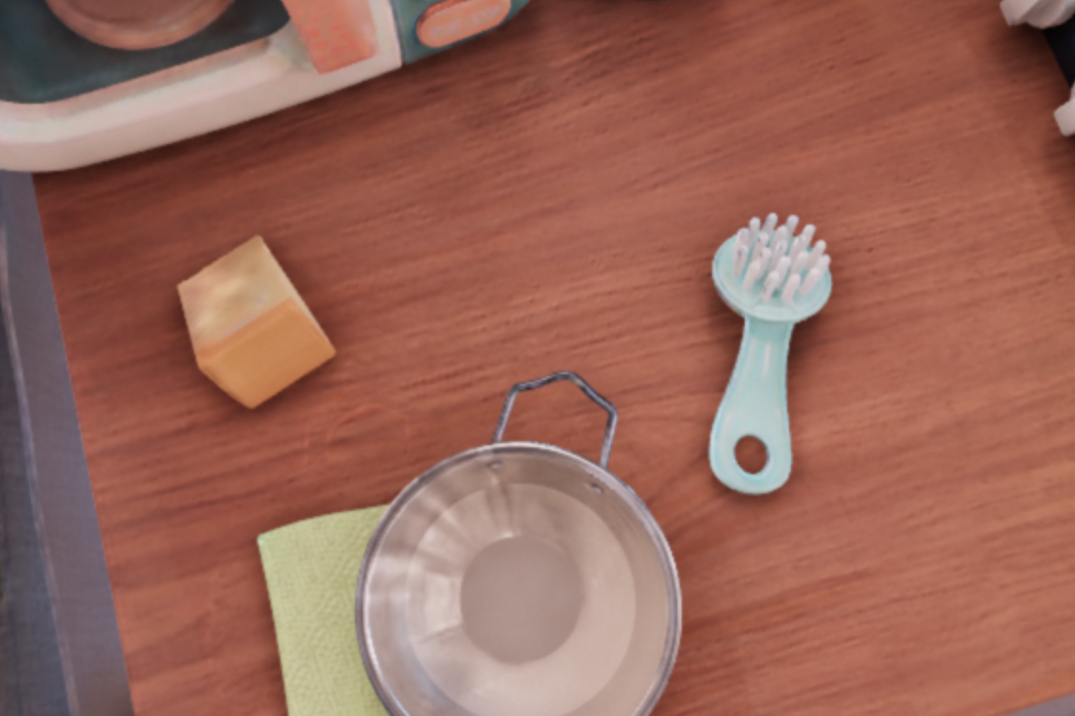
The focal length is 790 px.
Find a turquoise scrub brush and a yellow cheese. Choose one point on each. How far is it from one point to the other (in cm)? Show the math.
Turquoise scrub brush: pixel (745, 265), depth ≈ 27.9 cm
Yellow cheese: pixel (250, 288), depth ≈ 28.1 cm
Offset in the image plane ≈ 17.6 cm
Depth offset = 28.1 − 27.9 = 0.2 cm
Straight-line distance = √(offset in the image plane² + depth offset²) = √(17.6² + 0.2²) = 17.6 cm
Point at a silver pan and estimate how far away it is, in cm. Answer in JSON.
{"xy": [492, 574], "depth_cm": 26.8}
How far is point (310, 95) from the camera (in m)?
0.31
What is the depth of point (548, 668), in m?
0.26
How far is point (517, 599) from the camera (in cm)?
26.6
